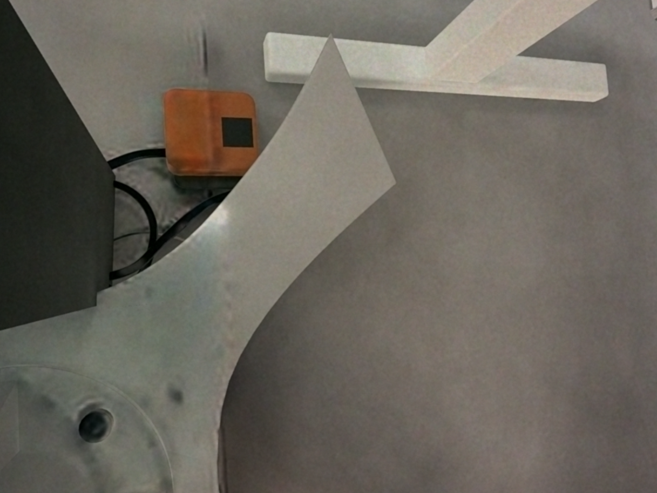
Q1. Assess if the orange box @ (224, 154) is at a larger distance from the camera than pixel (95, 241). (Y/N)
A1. Y.

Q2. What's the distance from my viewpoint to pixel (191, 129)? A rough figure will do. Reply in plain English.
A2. Seen from the camera, pixel (191, 129) lies at a depth of 51 cm.

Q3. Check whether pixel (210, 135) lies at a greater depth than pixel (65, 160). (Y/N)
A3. Y.

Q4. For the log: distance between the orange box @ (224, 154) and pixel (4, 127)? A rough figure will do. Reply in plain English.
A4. From the orange box @ (224, 154) to pixel (4, 127) it is 33 cm.

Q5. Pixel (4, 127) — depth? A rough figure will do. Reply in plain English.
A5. From where the picture was taken, pixel (4, 127) is about 20 cm away.

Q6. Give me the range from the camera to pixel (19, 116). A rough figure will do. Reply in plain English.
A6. The scene depth at pixel (19, 116) is 21 cm.

